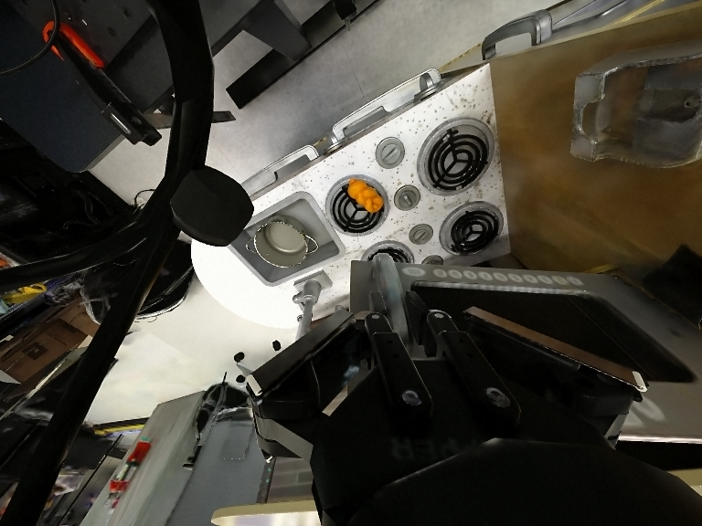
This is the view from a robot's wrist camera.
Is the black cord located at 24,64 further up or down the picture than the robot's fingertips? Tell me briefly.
The black cord located at 24,64 is further up in the picture.
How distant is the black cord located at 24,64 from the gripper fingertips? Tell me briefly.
The separation between the fingertips and the black cord located at 24,64 measures 39.3 centimetres.
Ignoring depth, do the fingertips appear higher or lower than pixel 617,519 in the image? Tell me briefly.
The fingertips are higher in the image.
